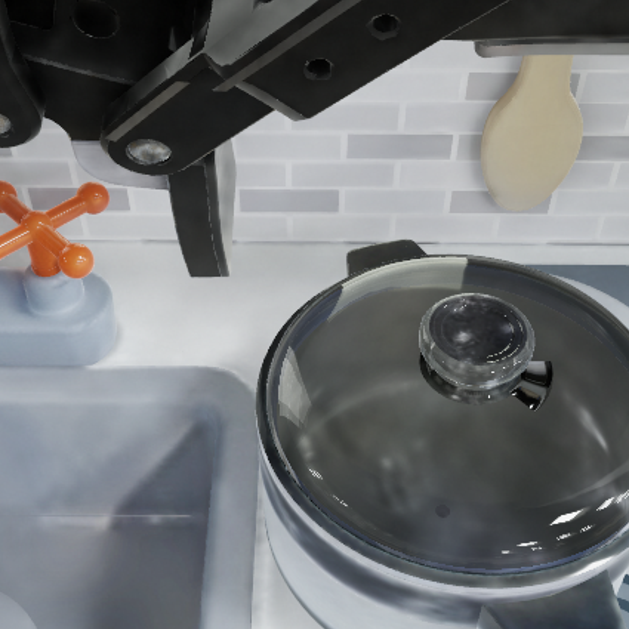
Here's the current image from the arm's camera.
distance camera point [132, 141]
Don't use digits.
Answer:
One hundred eleven millimetres
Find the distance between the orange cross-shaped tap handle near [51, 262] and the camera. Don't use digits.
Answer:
Three hundred forty-three millimetres
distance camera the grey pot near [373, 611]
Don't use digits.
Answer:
Two hundred fifty-eight millimetres
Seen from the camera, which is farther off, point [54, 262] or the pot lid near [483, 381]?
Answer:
Point [54, 262]
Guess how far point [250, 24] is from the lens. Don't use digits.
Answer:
Ninety-one millimetres
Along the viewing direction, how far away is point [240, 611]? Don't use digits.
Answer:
Two hundred ninety-one millimetres
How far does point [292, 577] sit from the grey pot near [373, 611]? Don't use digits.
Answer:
Thirty-five millimetres
